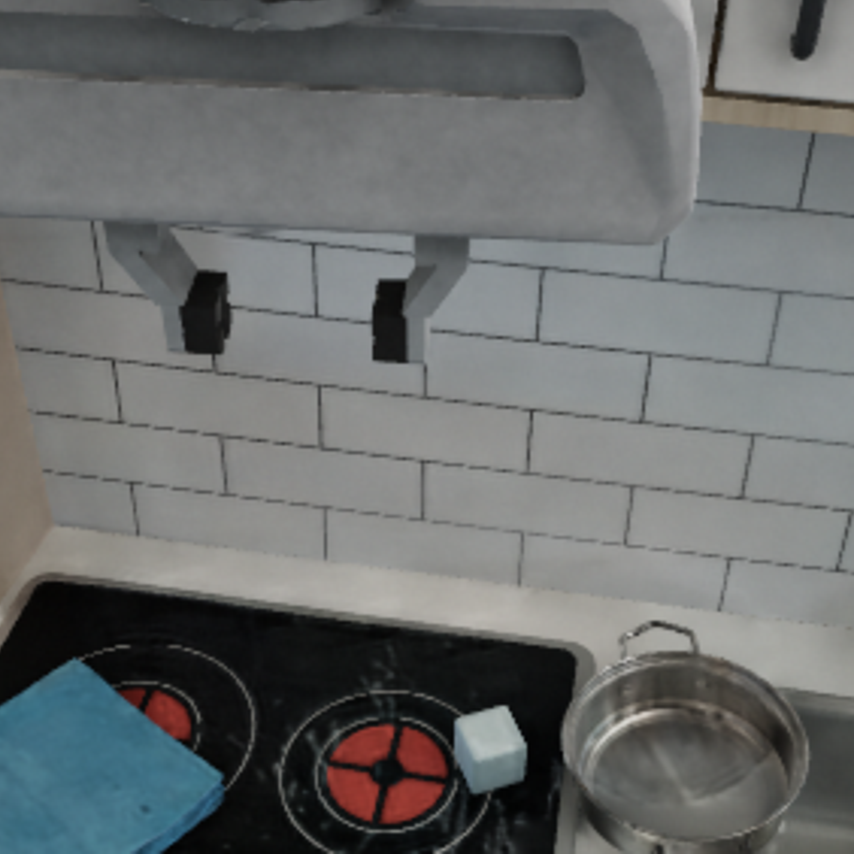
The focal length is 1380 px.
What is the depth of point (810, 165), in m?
0.53
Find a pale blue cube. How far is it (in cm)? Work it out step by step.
Pixel: (486, 740)
Edges: (479, 711), (501, 786)
Apparent size = sqrt((501 - 479)^2 + (786 - 711)^2) = 78 px
True size ≈ 3.2 cm
Distance = focal length * true size / apparent size = 1380 * 3.2 / 78 = 56.6 cm
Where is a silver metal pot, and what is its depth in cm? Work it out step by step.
Pixel: (707, 749)
Edges: (579, 690), (781, 825)
Apparent size = sqrt((781 - 579)^2 + (825 - 690)^2) = 243 px
True size ≈ 10.0 cm
Distance = focal length * true size / apparent size = 1380 * 10.0 / 243 = 56.8 cm
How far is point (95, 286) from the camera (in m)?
0.62
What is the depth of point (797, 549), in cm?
64.7
